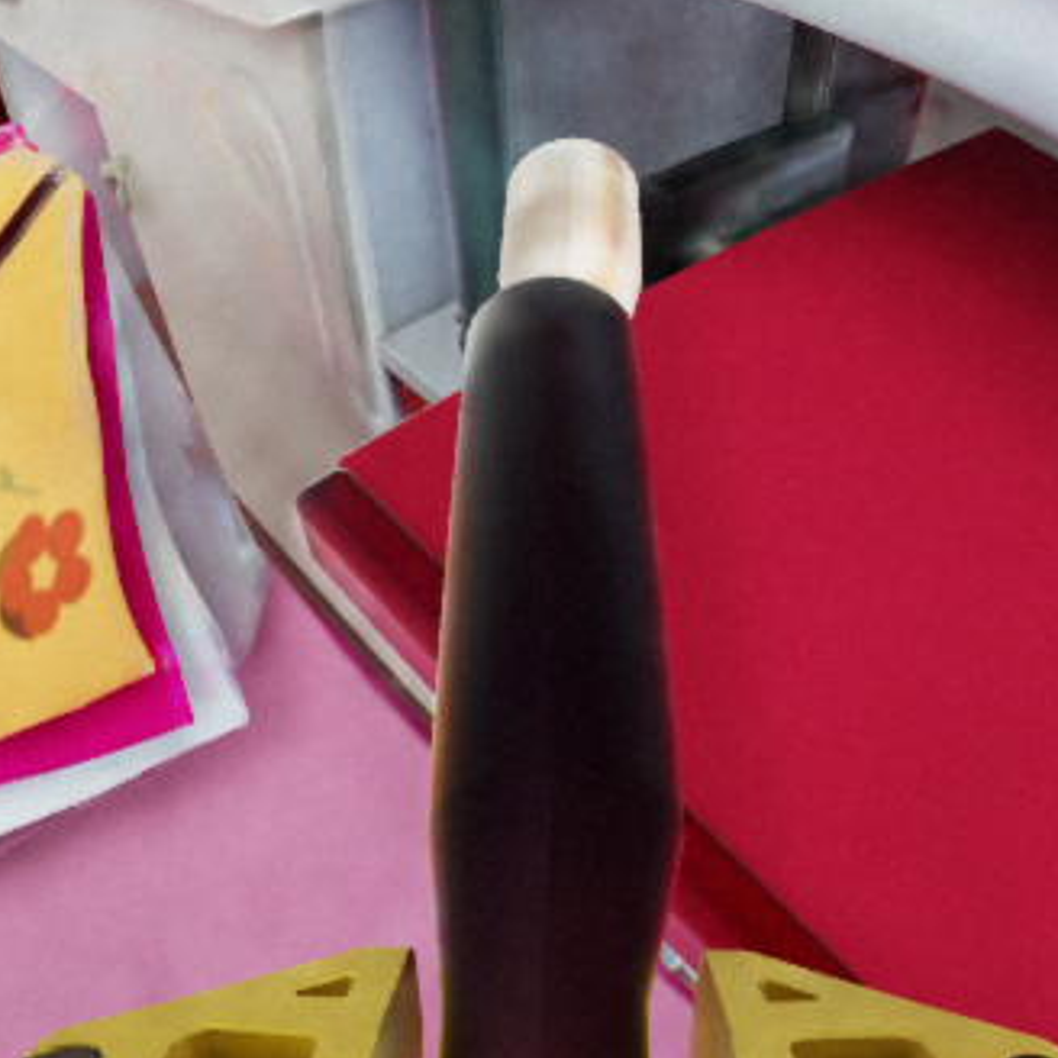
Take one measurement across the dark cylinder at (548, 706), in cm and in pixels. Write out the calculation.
Real span ≈ 2.3 cm
Edges: (436, 706), (674, 706)
Span in the image = 674 - 436 = 238 px
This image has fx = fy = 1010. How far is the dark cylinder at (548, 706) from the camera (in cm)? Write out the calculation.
Distance = focal length * real span / span in the image = 1010 * 2.3 / 238 = 9.8 cm
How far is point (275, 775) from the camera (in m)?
0.30
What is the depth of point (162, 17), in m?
0.48
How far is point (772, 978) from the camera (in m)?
0.08
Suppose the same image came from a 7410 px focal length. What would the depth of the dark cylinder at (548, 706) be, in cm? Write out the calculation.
Distance = focal length * real span / span in the image = 7410 * 2.3 / 238 = 71.6 cm
